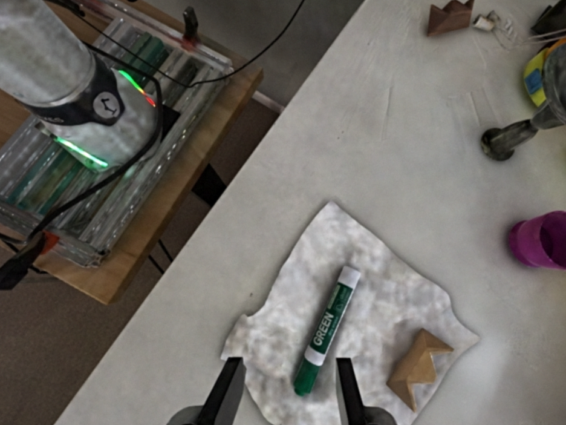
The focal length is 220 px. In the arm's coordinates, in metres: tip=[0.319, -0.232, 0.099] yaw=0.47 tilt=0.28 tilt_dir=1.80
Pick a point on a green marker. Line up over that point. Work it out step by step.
Green marker: at (317, 341)
Where the gripper would land: (289, 331)
Gap right in the image ≈ 0.025 m
Gap up in the image ≈ -0.010 m
Image right, in the arm's axes = (cos(yaw), sin(yaw)) = (cos(0.47), sin(0.47)) = (0.892, 0.453)
Image up, in the arm's axes = (-sin(yaw), cos(yaw)) = (-0.453, 0.892)
Move = gap right × image right + gap up × image up = 0.025 × (0.892, 0.453) + (-0.010) × (-0.453, 0.892) = (0.027, 0.002) m
Target = tip + move = (0.319, -0.232) + (0.027, 0.002) = (0.346, -0.230) m
Length of the move = √(0.027² + 0.002²) = 0.027 m
Lined up to begin with (within 0.02 m)? 0.027 ≥ 0.02, so no
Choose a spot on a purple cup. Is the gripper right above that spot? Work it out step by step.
Purple cup: at (535, 241)
Where the gripper would land: (289, 331)
Gap right in the image ≈ 0.237 m
Gap up in the image ≈ 0.080 m
Image right, in the arm's axes = (cos(yaw), sin(yaw)) = (cos(0.47), sin(0.47)) = (0.892, 0.453)
Image up, in the arm's axes = (-sin(yaw), cos(yaw)) = (-0.453, 0.892)
Move = gap right × image right + gap up × image up = 0.237 × (0.892, 0.453) + 0.080 × (-0.453, 0.892) = (0.175, 0.179) m
Target = tip + move = (0.319, -0.232) + (0.175, 0.179) = (0.494, -0.053) m
Length of the move = √(0.175² + 0.179²) = 0.250 m
Lined up (within 0.02 m)? 0.250 ≥ 0.02, so no
